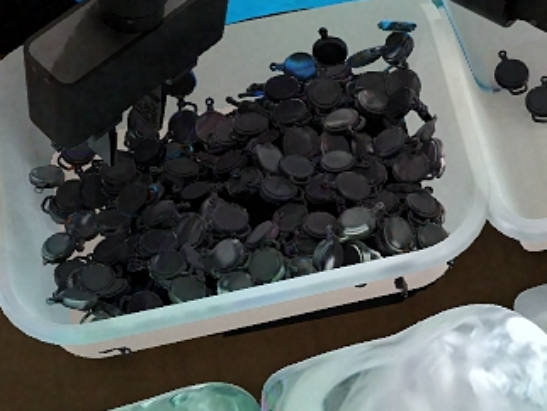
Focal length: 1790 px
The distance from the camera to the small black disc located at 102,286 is 1.23 meters.
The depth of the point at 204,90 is 1.34 meters.
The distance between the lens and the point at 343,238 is 1.20 meters.
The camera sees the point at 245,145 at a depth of 1.29 meters.
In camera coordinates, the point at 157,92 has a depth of 1.21 meters.
